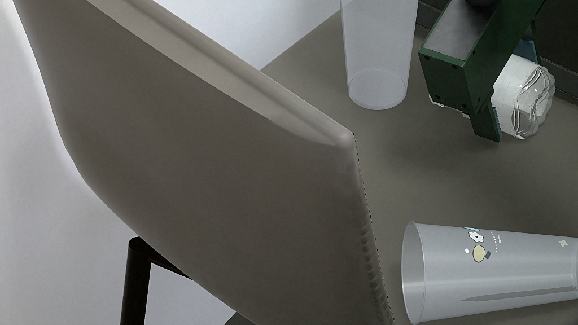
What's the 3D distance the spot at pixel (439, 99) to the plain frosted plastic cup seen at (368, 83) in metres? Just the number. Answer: 0.12
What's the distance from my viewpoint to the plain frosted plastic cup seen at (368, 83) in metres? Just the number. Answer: 1.93
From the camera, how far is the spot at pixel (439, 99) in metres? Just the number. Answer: 1.83
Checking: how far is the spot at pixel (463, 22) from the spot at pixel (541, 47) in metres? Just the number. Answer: 0.22
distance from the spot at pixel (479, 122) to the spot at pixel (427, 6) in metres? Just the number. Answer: 0.18
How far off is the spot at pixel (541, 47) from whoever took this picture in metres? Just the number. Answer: 1.98
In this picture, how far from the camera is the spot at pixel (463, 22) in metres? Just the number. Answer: 1.79
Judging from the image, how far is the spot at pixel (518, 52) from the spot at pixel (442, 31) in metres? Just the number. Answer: 0.16
